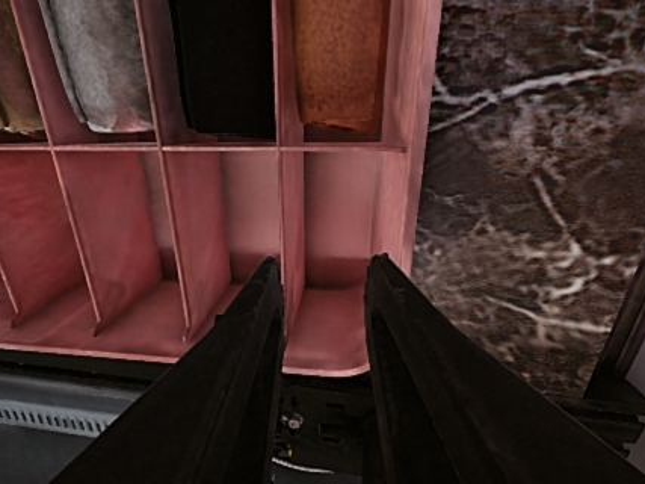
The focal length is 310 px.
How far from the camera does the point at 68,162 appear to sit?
0.163 m

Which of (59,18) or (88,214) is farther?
(88,214)

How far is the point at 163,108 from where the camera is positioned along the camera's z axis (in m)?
0.149

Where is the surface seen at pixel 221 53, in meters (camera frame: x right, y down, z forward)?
(-0.045, -0.083, 0.135)

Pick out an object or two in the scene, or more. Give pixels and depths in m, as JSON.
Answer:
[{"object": "orange brown rolled cloth", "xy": [340, 64], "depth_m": 0.135}]

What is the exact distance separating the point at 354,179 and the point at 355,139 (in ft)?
0.084

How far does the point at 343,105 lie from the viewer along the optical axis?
14.3cm

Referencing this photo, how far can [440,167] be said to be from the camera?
0.205 meters

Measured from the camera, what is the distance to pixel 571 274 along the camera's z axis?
0.221m

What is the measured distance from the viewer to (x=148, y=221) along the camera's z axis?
231 millimetres

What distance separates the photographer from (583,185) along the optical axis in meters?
0.201

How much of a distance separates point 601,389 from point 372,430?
0.197 metres

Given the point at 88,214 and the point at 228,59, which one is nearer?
the point at 228,59

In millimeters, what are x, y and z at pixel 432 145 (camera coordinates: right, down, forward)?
(71, -62, 201)

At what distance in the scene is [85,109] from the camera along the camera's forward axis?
15.7 cm

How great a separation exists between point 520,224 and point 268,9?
0.653ft

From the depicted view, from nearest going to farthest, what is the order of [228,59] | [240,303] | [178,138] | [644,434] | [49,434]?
[240,303] → [228,59] → [178,138] → [644,434] → [49,434]

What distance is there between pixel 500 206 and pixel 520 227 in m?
0.021
